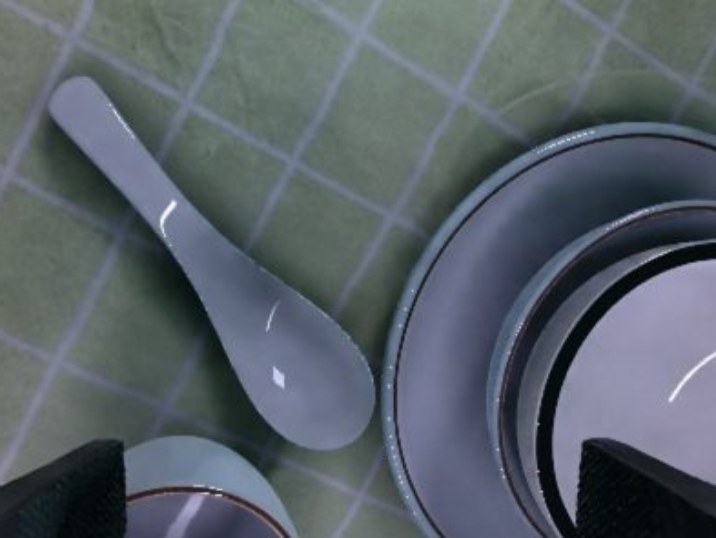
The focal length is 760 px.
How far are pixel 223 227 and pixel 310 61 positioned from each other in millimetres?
61

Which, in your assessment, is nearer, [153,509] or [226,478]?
[226,478]

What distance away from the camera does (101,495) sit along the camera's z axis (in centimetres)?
14.7

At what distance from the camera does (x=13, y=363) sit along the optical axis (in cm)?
24.7

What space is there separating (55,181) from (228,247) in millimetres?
59

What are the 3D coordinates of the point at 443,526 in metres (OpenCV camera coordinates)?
(0.030, 0.092, 0.271)

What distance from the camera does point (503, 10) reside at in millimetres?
265

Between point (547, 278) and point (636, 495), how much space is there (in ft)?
0.323

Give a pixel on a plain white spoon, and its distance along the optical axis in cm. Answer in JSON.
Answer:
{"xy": [323, 405], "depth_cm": 25.2}

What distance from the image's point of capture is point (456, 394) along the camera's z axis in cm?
27.5

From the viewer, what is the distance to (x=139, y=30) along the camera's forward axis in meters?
0.240

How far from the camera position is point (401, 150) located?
0.263 meters

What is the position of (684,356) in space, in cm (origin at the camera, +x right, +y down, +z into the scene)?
(11.5, 3.1, 27.3)

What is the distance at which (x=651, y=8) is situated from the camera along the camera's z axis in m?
0.277

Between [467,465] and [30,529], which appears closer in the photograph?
[30,529]

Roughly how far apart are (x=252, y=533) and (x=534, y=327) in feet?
0.387

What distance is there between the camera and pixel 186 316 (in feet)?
0.844

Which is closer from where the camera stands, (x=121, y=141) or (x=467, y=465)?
(x=121, y=141)
